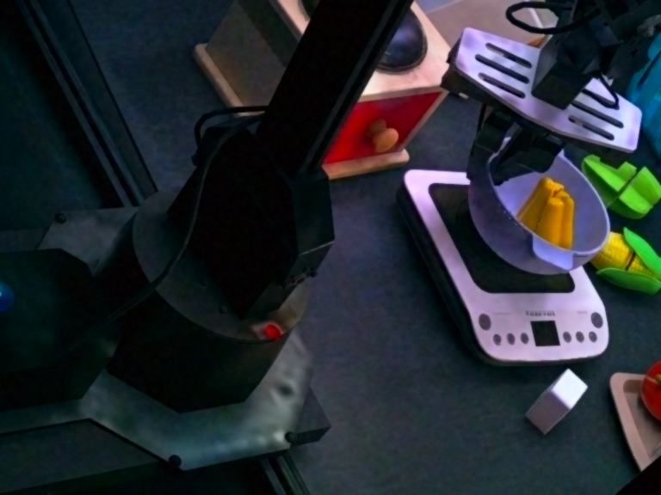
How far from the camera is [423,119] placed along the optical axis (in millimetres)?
1282

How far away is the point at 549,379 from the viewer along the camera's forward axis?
1237mm

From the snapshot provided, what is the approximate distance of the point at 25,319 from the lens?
2.946 feet

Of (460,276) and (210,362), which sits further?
(460,276)

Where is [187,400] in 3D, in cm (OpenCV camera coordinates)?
(-9.0, 9.6, 96.5)

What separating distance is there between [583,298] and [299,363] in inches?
12.47

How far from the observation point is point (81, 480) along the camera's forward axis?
0.913 meters

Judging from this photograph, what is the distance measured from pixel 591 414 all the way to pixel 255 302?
0.408m

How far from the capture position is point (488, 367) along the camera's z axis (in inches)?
47.58

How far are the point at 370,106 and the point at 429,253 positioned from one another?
0.127m

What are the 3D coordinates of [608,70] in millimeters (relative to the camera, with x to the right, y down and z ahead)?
(191, -122, 1062)

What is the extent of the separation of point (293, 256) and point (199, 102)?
1.215ft

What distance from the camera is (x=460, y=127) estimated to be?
4.610 ft

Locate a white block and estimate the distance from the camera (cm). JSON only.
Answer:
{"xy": [571, 389], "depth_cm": 118.0}

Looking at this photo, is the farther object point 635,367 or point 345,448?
point 635,367

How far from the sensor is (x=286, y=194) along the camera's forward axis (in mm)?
884

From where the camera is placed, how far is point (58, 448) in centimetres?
91.4

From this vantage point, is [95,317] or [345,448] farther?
[345,448]
